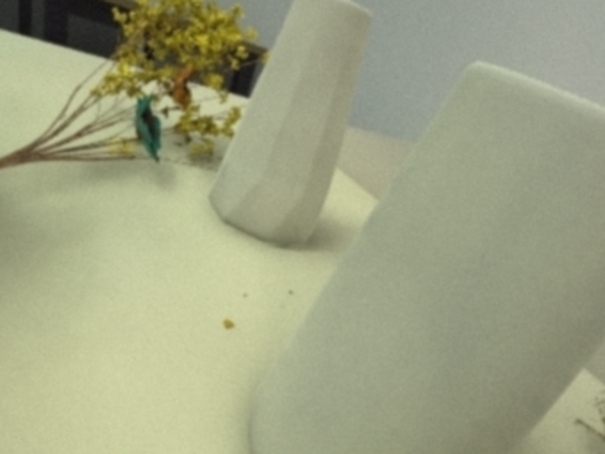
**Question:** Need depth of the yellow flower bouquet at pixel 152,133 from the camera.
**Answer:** Depth: 10.6 in.

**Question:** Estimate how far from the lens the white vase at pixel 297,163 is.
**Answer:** Around 9.3 in.

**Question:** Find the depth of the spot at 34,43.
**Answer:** Roughly 17.3 in.

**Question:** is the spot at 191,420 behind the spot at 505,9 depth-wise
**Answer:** no

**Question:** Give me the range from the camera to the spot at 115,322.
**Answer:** Estimated at 6.1 in.

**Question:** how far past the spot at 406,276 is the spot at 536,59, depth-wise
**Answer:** Looks like 25.6 in.

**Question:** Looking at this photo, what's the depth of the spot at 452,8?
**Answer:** 34.7 in from the camera.

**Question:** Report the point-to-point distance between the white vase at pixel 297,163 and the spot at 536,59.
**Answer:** About 27.4 in.

